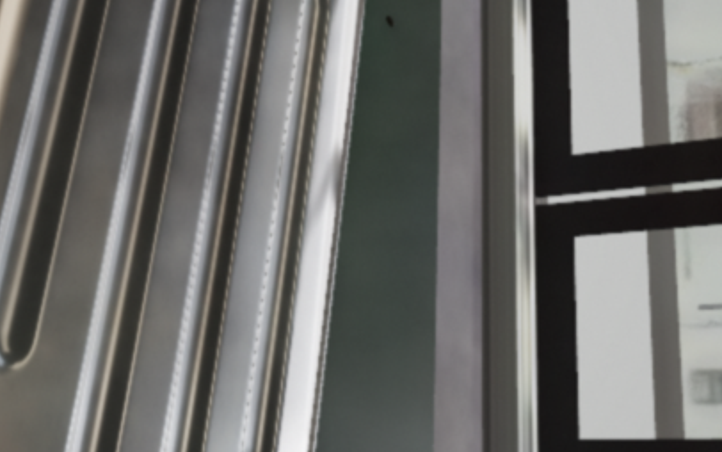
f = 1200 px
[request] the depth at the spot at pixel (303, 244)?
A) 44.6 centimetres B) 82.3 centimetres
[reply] A
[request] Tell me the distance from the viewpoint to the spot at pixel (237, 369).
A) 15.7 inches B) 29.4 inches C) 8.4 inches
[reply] A
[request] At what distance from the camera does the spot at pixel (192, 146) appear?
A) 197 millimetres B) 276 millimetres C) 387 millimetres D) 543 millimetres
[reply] C
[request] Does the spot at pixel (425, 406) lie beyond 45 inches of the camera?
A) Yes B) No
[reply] B
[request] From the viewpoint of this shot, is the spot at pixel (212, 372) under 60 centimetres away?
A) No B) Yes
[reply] B
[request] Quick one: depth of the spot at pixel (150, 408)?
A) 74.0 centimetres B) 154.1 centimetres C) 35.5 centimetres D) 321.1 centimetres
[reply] C
